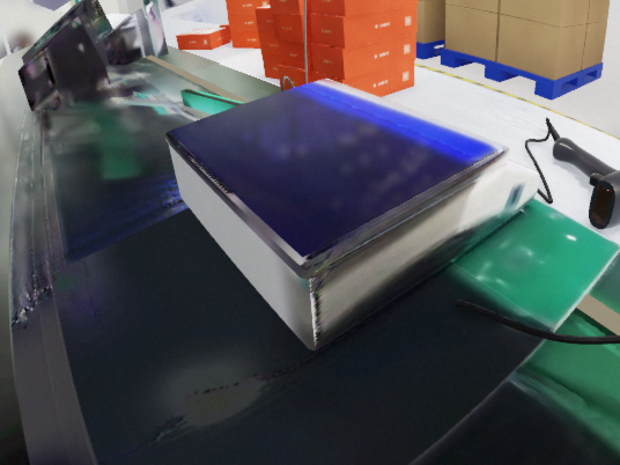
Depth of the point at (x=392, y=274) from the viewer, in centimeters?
Approximately 31.9 cm
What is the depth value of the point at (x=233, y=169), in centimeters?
Approximately 36.0 cm
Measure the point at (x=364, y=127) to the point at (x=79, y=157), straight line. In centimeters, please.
Approximately 68.2 cm
